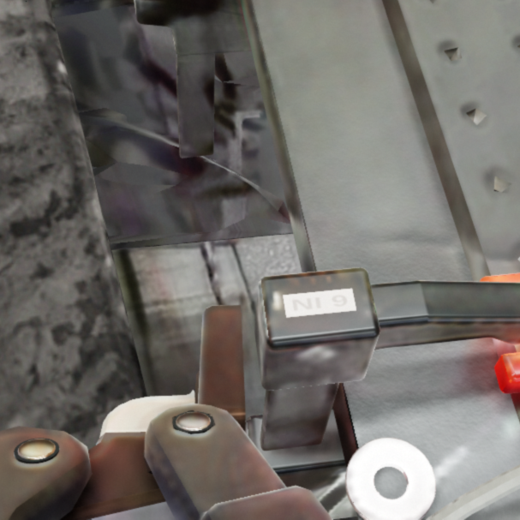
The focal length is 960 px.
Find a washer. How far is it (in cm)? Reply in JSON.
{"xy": [421, 473], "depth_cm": 24.0}
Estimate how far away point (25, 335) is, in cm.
27.8
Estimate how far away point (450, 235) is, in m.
0.283
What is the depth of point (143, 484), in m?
0.115
